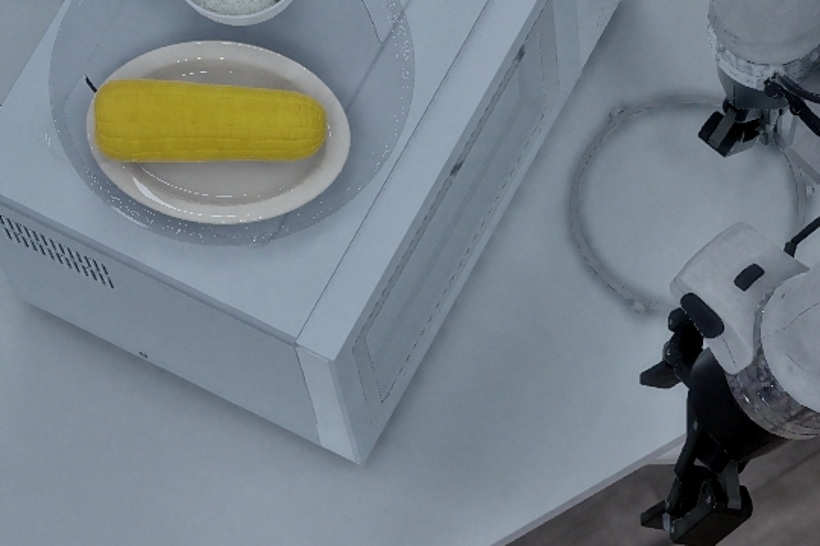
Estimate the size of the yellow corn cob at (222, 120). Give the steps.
Real span: about 15.7 cm
Edge pixels: (94, 120), (326, 120)
Span in the image = 326 - 94 = 232 px
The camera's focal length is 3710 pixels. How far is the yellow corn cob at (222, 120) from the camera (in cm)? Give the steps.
Distance from the camera = focal length * real span / span in the image = 3710 * 15.7 / 232 = 251.1 cm
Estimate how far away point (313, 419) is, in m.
2.675
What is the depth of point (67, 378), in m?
2.789
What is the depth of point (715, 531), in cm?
224.5
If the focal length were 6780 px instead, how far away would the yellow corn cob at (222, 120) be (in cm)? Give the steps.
Distance from the camera = focal length * real span / span in the image = 6780 * 15.7 / 232 = 458.8 cm
